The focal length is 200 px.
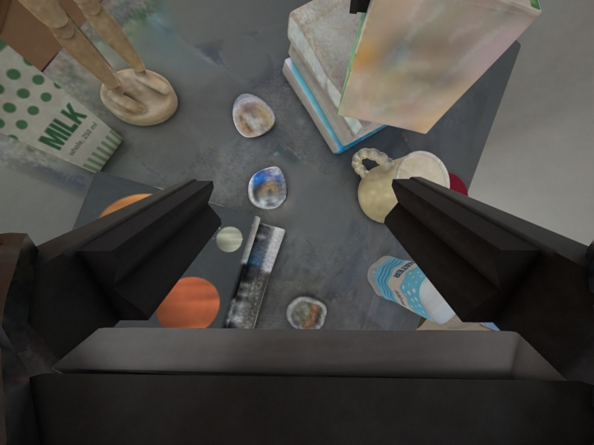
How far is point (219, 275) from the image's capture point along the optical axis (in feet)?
0.737

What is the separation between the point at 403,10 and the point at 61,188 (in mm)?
354

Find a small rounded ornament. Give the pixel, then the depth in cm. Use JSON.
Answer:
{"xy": [267, 192], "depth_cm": 28.5}

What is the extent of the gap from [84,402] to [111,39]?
286 millimetres

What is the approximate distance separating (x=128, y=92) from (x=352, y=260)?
362 mm

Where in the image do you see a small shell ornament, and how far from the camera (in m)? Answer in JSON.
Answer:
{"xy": [255, 124], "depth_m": 0.284}

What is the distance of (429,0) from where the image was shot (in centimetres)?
8.8

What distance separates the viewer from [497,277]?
43 mm

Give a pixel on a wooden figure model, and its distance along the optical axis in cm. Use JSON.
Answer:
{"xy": [136, 85], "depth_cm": 23.8}

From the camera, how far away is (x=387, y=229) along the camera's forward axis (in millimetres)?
330

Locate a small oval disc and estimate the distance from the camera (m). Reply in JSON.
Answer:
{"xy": [303, 315], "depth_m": 0.287}

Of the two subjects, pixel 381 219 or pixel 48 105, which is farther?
pixel 381 219

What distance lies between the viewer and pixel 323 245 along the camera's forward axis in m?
0.303

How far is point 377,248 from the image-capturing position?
0.324m

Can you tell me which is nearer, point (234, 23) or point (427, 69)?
point (427, 69)

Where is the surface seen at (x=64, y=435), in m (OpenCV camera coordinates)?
(-0.019, 0.017, 0.016)

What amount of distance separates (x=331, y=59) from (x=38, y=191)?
36.4 centimetres

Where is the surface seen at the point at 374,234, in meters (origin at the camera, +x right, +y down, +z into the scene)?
(0.124, 0.019, 0.324)

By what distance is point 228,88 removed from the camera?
28.2 centimetres

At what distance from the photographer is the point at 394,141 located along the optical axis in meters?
0.341

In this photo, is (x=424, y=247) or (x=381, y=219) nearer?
(x=424, y=247)
